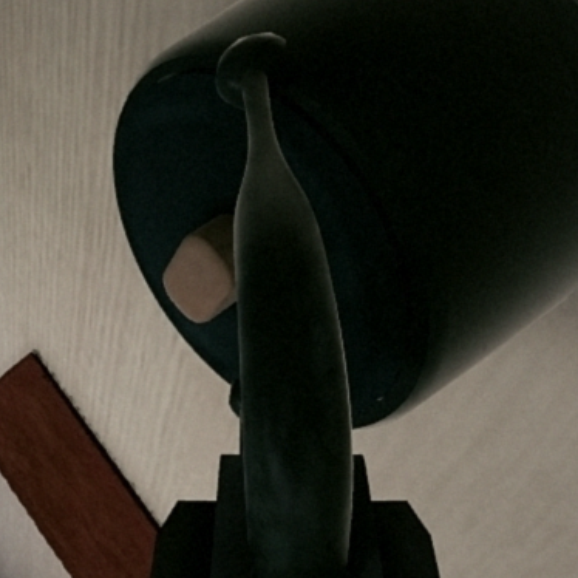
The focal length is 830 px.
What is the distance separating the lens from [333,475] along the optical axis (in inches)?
2.90

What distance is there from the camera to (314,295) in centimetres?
7.8

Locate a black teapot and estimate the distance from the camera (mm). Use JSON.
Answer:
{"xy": [493, 68], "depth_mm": 136}

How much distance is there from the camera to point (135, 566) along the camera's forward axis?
1.432 ft

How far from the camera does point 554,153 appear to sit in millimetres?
141

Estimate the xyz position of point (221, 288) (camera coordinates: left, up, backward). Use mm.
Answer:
(11, 0, -140)

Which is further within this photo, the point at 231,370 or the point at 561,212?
the point at 231,370

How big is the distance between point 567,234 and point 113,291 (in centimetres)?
21.0

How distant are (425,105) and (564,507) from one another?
0.137 meters

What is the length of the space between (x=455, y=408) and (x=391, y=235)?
0.379 feet

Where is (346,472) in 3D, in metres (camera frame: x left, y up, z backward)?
(-0.005, -0.016, -0.075)

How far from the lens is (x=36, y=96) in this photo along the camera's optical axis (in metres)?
0.291

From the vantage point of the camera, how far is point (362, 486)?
0.098 m

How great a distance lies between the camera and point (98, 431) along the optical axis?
15.68 inches

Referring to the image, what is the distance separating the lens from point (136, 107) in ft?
0.491

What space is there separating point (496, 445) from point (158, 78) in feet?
0.455

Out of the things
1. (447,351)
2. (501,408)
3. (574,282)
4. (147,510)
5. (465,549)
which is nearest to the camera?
(447,351)
